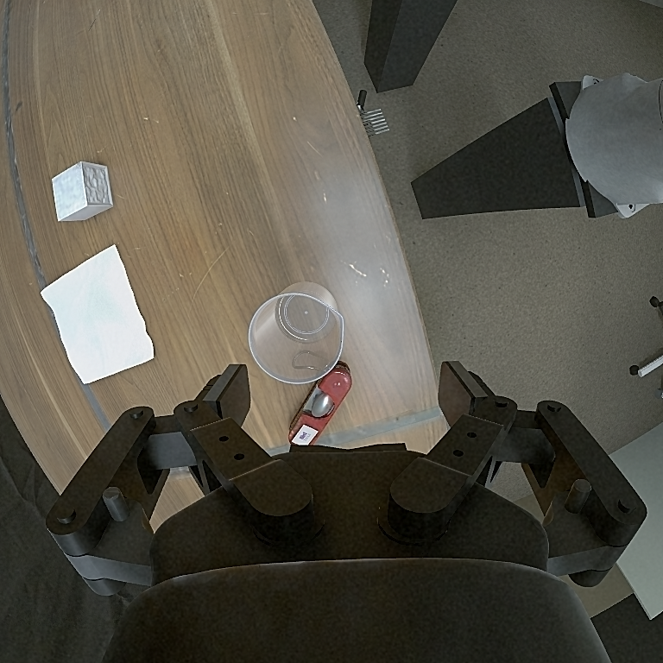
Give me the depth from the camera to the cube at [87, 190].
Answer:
0.29 m
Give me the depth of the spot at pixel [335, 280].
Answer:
0.35 m
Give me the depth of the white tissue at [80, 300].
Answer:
0.36 m
